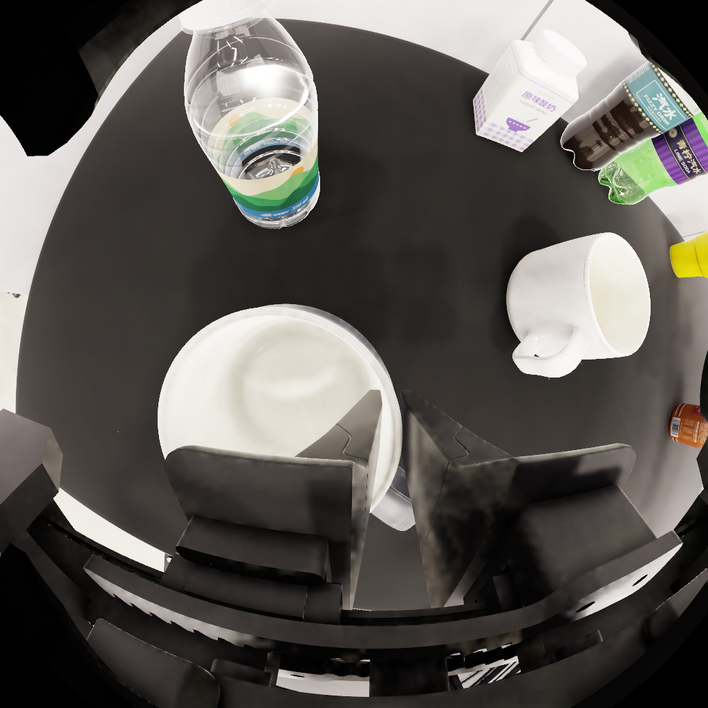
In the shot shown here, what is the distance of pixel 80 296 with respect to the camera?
0.622 ft

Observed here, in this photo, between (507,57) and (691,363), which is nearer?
(507,57)

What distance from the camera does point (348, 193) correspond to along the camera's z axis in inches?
8.22

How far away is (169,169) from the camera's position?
193 millimetres

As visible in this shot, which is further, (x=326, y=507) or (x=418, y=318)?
(x=418, y=318)

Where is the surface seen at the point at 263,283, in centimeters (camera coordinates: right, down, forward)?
(-6.5, -5.0, 20.6)

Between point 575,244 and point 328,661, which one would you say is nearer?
point 328,661

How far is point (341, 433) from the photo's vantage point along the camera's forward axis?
7.0 centimetres

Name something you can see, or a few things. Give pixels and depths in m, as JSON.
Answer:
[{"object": "cola bottle", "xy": [593, 131], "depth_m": 0.172}, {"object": "white bottle", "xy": [506, 94], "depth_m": 0.154}, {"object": "white cup", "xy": [565, 283], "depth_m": 0.152}, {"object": "clear water bottle", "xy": [230, 101], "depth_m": 0.075}]

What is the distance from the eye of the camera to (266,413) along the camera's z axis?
6.55 inches

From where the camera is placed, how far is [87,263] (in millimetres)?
189

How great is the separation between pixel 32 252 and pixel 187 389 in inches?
12.40

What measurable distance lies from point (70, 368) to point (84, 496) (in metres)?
0.131

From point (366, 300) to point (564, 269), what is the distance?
13.8 centimetres

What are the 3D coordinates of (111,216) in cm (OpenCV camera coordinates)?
(-21.8, -12.3, 18.9)

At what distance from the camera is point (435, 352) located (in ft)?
0.720

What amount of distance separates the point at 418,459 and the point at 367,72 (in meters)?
0.330

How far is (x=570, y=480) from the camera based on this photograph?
35mm
